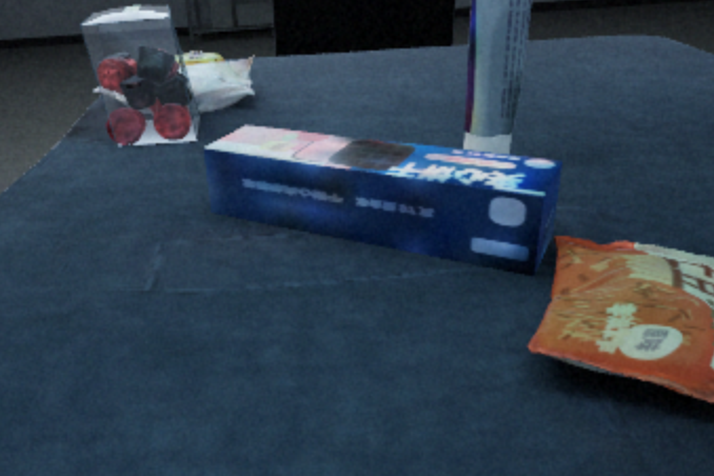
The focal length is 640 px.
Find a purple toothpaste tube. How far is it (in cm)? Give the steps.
Pixel: (485, 102)
Edge pixels: (469, 33), (528, 35)
Apparent span = √((528 - 469)² + (35 - 33)²) = 59 px
Real span ≈ 3.9 cm
Depth = focal length · real span / apparent span = 640 · 3.9 / 59 = 42.3 cm
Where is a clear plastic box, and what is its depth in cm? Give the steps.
Pixel: (146, 66)
Edge pixels: (123, 8), (158, 143)
Apparent span = √((158 - 123)² + (143 - 8)²) = 139 px
Real span ≈ 12.0 cm
Depth = focal length · real span / apparent span = 640 · 12.0 / 139 = 55.3 cm
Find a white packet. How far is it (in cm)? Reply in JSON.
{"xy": [209, 91], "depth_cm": 67.7}
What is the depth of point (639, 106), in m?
0.593
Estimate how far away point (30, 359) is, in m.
0.311
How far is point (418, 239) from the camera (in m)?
0.371
